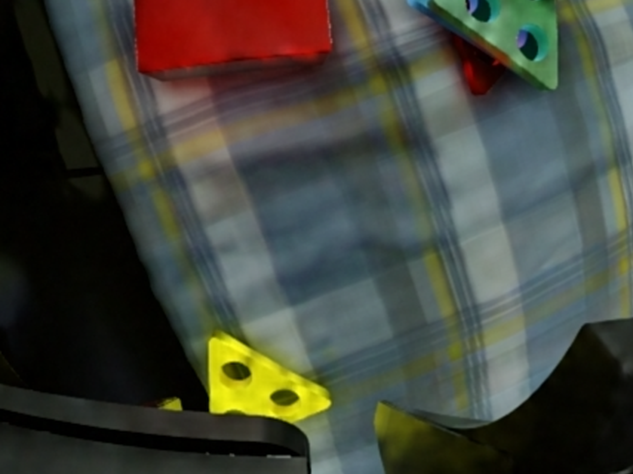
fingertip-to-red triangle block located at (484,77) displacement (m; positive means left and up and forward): -0.07, 0.10, 0.05
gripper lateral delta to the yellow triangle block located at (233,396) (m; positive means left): 0.02
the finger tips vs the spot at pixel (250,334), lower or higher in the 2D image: lower
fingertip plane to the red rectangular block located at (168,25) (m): 0.04
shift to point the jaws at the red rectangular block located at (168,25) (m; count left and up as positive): 0.03, 0.12
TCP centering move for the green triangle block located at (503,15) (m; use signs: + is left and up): -0.08, 0.12
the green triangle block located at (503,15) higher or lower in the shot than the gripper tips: higher
